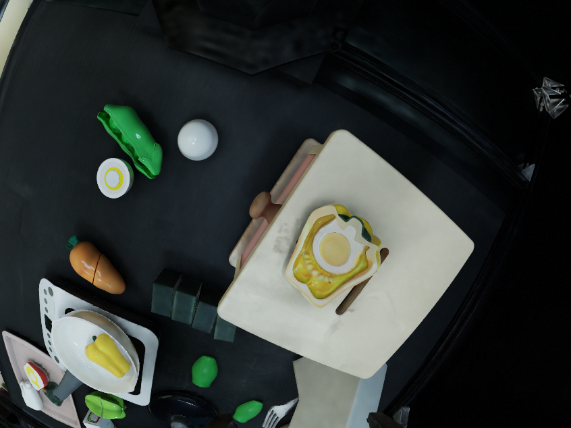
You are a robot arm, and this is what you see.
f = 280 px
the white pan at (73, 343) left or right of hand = left
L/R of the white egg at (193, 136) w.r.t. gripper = left
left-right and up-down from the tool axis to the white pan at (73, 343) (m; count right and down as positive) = -0.276, 0.077
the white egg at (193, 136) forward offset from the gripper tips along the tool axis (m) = 0.140
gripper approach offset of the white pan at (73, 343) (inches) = 5.0
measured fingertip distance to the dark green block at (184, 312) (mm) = 183
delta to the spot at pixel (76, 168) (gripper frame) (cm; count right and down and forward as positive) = -24.4, -13.3, 15.1
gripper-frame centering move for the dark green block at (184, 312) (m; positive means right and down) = -0.112, 0.018
